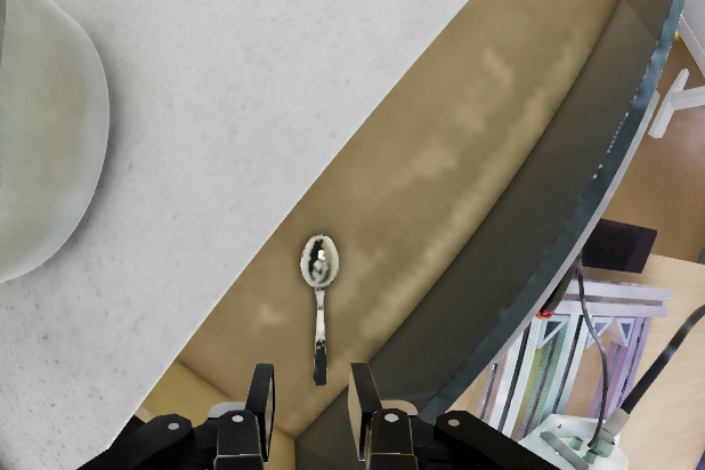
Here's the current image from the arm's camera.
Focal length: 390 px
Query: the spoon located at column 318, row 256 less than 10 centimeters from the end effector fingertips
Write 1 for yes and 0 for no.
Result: 0
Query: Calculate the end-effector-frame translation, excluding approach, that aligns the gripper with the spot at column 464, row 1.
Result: right 8.8 centimeters; up 18.9 centimeters
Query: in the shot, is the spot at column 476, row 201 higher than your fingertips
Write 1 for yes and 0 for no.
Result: 1
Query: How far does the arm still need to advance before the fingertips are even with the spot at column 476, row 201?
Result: 22.7 centimeters
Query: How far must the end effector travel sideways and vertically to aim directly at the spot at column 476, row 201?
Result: right 17.0 centimeters; up 6.5 centimeters
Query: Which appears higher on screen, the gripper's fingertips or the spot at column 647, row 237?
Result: the spot at column 647, row 237
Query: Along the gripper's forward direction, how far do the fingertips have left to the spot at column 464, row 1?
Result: 5.9 centimeters
